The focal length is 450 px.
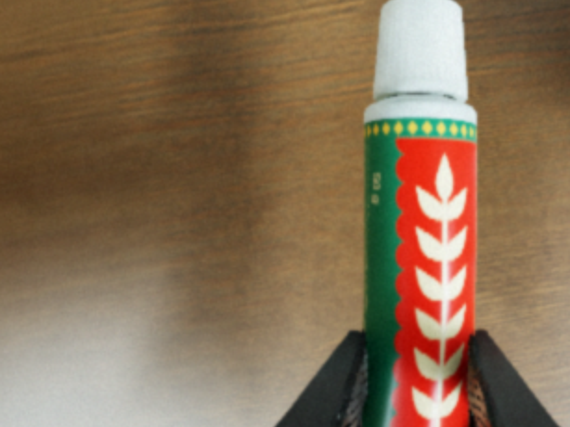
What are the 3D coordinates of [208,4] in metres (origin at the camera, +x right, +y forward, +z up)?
(-0.022, 0.160, 0.071)

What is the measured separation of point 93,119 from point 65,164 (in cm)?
1.8

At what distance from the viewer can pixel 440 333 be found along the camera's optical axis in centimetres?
7.3

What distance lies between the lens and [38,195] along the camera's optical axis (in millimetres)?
182

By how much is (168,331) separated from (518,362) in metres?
0.120

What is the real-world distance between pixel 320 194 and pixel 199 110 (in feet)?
0.161

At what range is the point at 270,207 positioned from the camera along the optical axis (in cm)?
16.0

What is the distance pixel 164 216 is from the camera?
0.170 metres

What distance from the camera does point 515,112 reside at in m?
0.135

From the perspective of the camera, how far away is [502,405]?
5.6 cm

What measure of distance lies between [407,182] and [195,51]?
0.371 feet

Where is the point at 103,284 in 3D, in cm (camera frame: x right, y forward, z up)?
(-5.6, 17.8, -2.3)

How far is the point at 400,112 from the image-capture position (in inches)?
2.88

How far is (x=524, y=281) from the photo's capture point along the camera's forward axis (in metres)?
0.139
